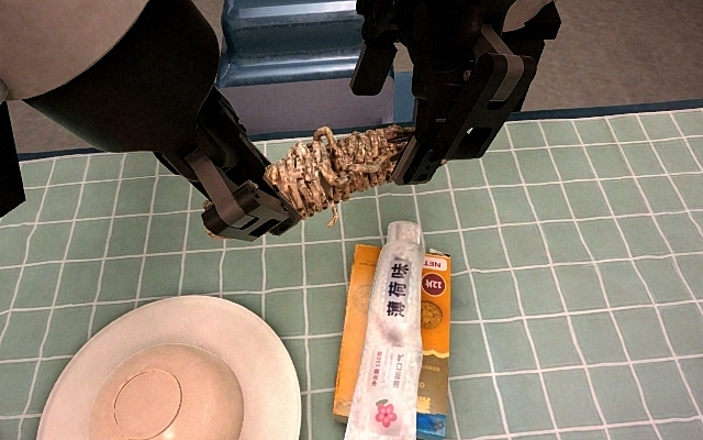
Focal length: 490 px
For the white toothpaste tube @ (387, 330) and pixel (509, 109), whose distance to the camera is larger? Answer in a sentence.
Between the white toothpaste tube @ (387, 330) and pixel (509, 109), the greater distance from the camera belongs to the white toothpaste tube @ (387, 330).
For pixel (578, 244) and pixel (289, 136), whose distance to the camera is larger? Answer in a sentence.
Between pixel (578, 244) and pixel (289, 136), the greater distance from the camera belongs to pixel (289, 136).
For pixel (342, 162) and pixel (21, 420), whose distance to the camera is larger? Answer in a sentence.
Between pixel (342, 162) and pixel (21, 420), the greater distance from the camera belongs to pixel (21, 420).
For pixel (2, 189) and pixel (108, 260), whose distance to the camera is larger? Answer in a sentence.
Between pixel (2, 189) and pixel (108, 260), the greater distance from the camera belongs to pixel (108, 260).
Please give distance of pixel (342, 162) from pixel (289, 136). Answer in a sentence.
Pixel (342, 162) and pixel (289, 136) are 10.1 in apart.
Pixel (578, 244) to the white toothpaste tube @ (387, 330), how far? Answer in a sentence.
Measured point to point, pixel (578, 244) and the white toothpaste tube @ (387, 330) are 8.6 in apart.
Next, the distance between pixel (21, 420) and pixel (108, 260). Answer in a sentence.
In the real scene, pixel (21, 420) and pixel (108, 260) are separated by 5.9 in, point to point.
